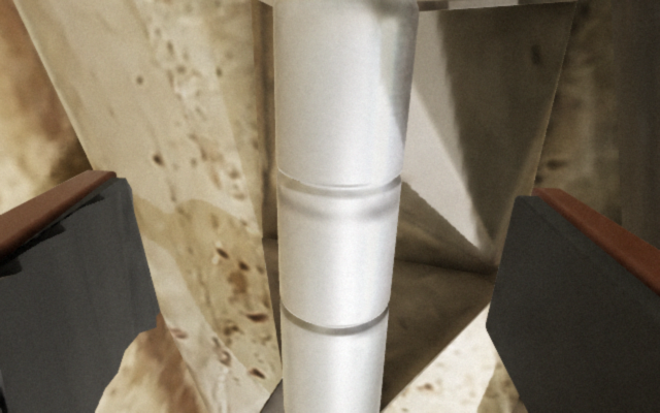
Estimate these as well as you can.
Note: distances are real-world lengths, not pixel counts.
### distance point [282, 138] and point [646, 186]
Around 8 cm, point to point.

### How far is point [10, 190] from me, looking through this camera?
It's roughly 20 cm from the lens.

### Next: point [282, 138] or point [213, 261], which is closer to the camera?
point [282, 138]

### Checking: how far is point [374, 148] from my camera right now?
Point [374, 148] sits about 8 cm away.

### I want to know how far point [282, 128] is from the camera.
It's roughly 8 cm from the lens.

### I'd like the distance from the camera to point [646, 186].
It's roughly 9 cm from the lens.

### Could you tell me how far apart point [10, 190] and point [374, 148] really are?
Best guess: 21 cm.

